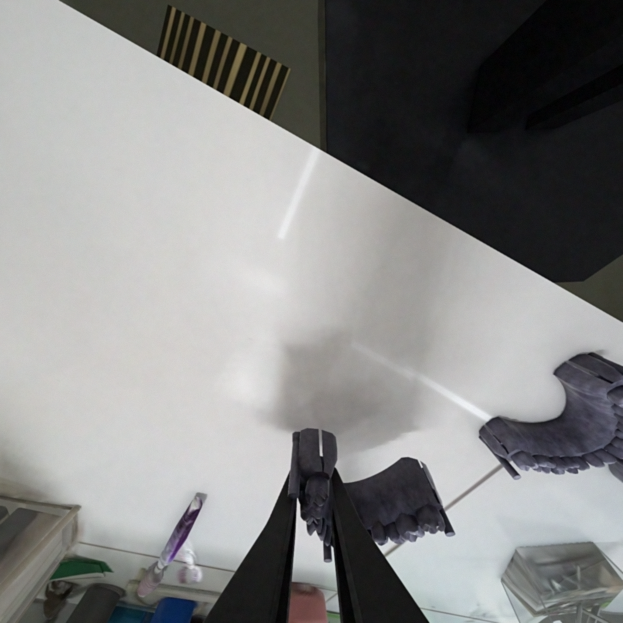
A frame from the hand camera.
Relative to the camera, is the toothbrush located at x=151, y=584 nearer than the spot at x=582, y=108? Yes.
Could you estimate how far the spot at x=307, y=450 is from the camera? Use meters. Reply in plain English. The spot at x=307, y=450 sits 0.091 m from the camera.
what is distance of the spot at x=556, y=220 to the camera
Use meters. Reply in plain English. The estimated depth of the spot at x=556, y=220 from the camera is 0.372 m.
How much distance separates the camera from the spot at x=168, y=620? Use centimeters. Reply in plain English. From where the picture was taken, the spot at x=168, y=620 is about 24.3 cm away.
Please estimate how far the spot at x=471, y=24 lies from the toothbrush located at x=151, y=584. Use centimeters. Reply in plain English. Taking depth into account, the spot at x=471, y=24 and the toothbrush located at x=151, y=584 are 80.3 cm apart.
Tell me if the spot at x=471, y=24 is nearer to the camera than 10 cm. No.
